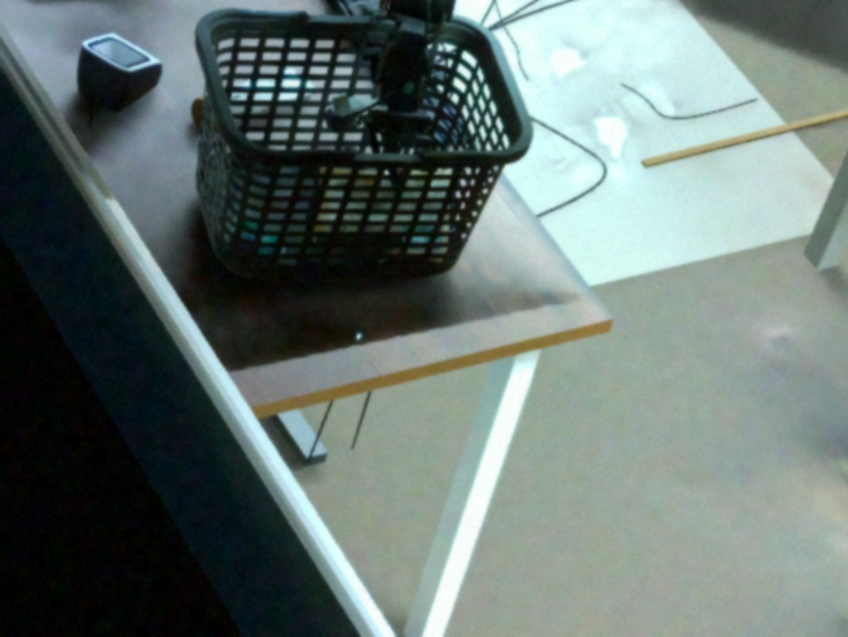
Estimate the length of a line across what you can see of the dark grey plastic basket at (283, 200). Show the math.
Real size ≈ 45.2 cm
Edges: (199, 144), (529, 144)
Size in the image = 529 - 199 = 330 px
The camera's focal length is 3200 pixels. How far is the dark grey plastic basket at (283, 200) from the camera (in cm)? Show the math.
Distance = focal length · real size / size in the image = 3200 · 45.2 / 330 = 438.3 cm
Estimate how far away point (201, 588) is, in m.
3.488
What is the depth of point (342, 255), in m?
4.359
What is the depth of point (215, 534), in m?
3.520
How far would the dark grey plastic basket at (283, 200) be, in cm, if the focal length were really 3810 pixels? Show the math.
Distance = focal length · real size / size in the image = 3810 · 45.2 / 330 = 521.9 cm
